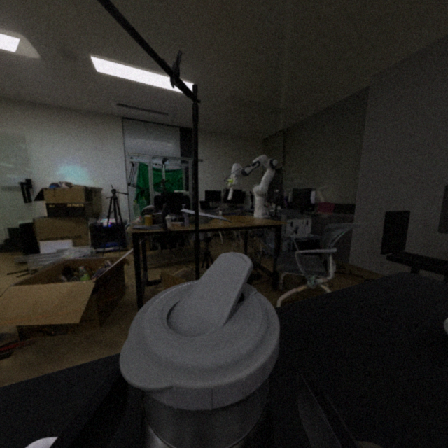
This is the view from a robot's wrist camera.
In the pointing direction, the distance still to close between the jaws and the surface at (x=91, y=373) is 20.2 cm.
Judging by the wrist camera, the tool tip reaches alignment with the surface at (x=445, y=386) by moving down.
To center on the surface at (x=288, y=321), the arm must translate right.
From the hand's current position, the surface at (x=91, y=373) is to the left.
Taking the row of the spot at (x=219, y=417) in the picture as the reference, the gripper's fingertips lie above it.
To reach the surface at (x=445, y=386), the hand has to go right.
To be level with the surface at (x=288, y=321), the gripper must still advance 32.8 cm.
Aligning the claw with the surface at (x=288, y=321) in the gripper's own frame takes 16.6 cm right and 15.3 cm down.
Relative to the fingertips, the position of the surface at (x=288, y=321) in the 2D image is higher.
